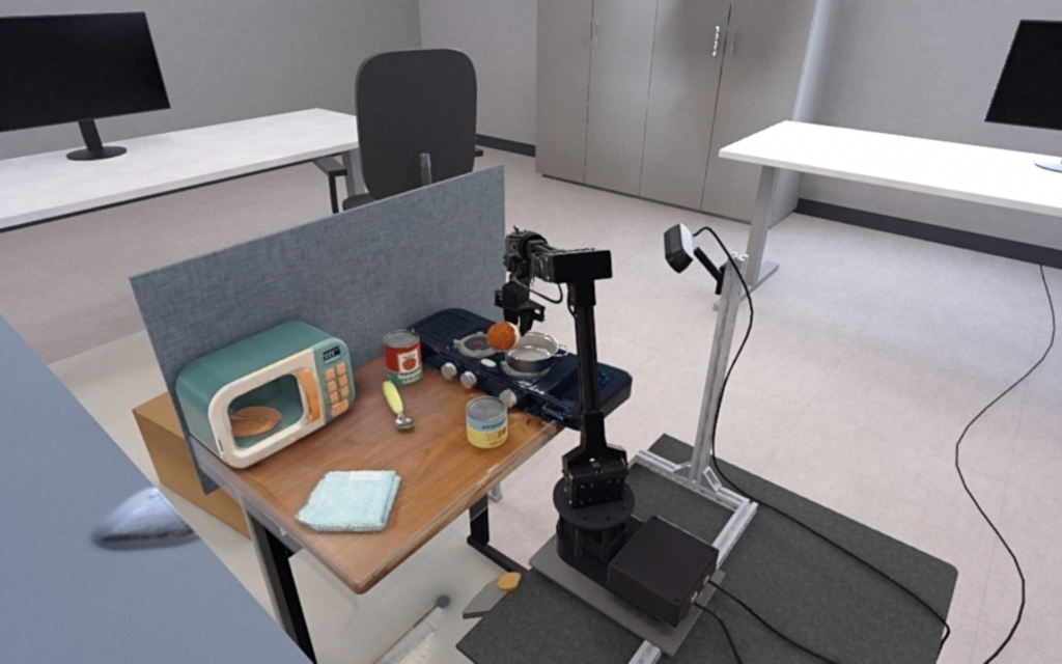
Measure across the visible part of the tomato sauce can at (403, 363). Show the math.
Real size ≈ 10.3 cm
Opposite edges: (399, 331), (406, 385)
Size in pixels = √((406 − 399)² + (385 − 331)²) = 54 px
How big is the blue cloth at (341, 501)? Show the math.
Real size ≈ 12.1 cm
Opposite edges: (306, 501), (393, 501)
Size in pixels = 393 − 306 = 87 px
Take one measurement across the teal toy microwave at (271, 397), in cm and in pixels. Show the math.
Real size ≈ 18.0 cm
Opposite edges: (247, 338), (290, 443)
Size in pixels = √((290 − 247)² + (443 − 338)²) = 113 px
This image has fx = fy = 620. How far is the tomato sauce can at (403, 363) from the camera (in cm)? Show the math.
Depth = focal length × real size / size in pixels = 620 × 10.3 / 54 = 118.3 cm
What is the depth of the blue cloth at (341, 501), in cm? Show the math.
Depth = focal length × real size / size in pixels = 620 × 12.1 / 87 = 86.2 cm
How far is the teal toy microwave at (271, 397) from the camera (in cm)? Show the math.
Depth = focal length × real size / size in pixels = 620 × 18.0 / 113 = 98.8 cm
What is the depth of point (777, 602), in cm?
79.6
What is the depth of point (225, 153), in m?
2.406
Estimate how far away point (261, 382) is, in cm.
91.3
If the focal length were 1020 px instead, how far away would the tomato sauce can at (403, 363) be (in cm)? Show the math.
Depth = focal length × real size / size in pixels = 1020 × 10.3 / 54 = 194.6 cm
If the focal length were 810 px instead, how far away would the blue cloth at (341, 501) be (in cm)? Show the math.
Depth = focal length × real size / size in pixels = 810 × 12.1 / 87 = 112.7 cm
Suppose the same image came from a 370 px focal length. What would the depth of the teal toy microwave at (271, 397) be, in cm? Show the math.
Depth = focal length × real size / size in pixels = 370 × 18.0 / 113 = 58.9 cm
